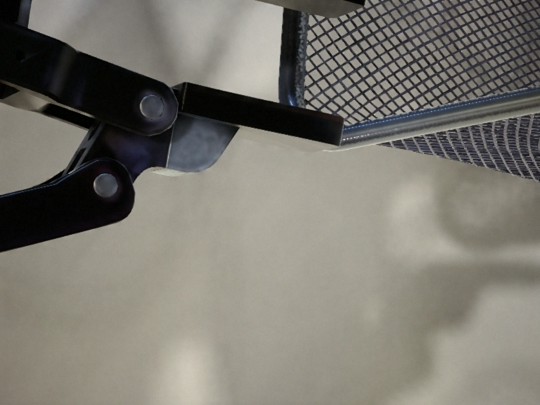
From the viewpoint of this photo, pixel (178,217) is 64.0 cm away.
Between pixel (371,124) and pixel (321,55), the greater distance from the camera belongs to pixel (321,55).
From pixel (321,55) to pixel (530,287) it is 12.0 cm.
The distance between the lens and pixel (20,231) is 38.6 cm.
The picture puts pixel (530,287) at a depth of 54.0 cm.
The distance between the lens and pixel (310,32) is 62.1 cm.
